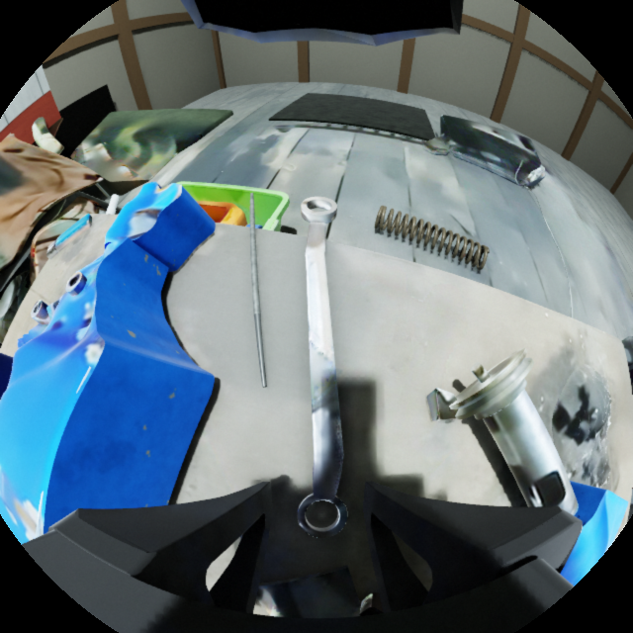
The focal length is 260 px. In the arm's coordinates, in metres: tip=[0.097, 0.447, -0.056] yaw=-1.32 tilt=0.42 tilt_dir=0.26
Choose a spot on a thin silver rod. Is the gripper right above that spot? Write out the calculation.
Thin silver rod: at (255, 281)
Spot straight below the gripper: (317, 490)
Gap right in the picture ≈ -0.040 m
Gap up in the picture ≈ 0.119 m
Picture right, in the arm's axes = (cos(yaw), sin(yaw)) = (cos(-1.32), sin(-1.32)) = (0.248, -0.969)
Picture up, in the arm's axes = (-sin(yaw), cos(yaw)) = (0.969, 0.248)
Move = gap right · picture right + gap up · picture up = -0.040 · (0.248, -0.969) + 0.119 · (0.969, 0.248) = (0.105, 0.068) m
New position = tip + move = (0.097, 0.447) + (0.105, 0.068) = (0.202, 0.515) m
Distance to move = √(0.105² + 0.068²) = 0.125 m
Lined up (within 0.02 m)? 0.125 ≥ 0.02, so no
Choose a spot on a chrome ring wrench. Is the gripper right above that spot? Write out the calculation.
Chrome ring wrench: at (329, 466)
Spot straight below the gripper: (317, 490)
Gap right in the picture ≈ 0.005 m
Gap up in the picture ≈ 0.012 m
Picture right, in the arm's axes = (cos(yaw), sin(yaw)) = (cos(-1.32), sin(-1.32)) = (0.248, -0.969)
Picture up, in the arm's axes = (-sin(yaw), cos(yaw)) = (0.969, 0.248)
Move = gap right · picture right + gap up · picture up = 0.005 · (0.248, -0.969) + 0.012 · (0.969, 0.248) = (0.013, -0.002) m
New position = tip + move = (0.097, 0.447) + (0.013, -0.002) = (0.110, 0.445) m
Distance to move = √(0.013² + (-0.002)²) = 0.013 m
Lined up (within 0.02 m)? 0.013 < 0.02, so yes
